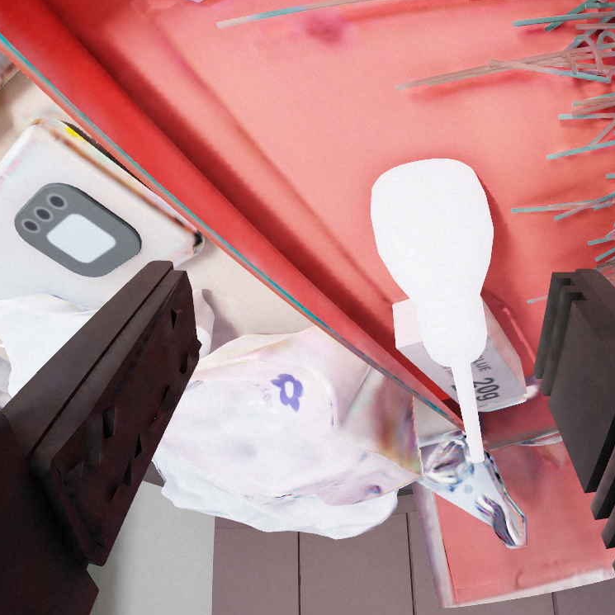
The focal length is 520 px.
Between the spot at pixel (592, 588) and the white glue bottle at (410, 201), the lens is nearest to the white glue bottle at (410, 201).
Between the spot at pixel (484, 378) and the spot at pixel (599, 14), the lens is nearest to the spot at pixel (599, 14).
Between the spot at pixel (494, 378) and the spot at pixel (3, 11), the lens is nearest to the spot at pixel (3, 11).
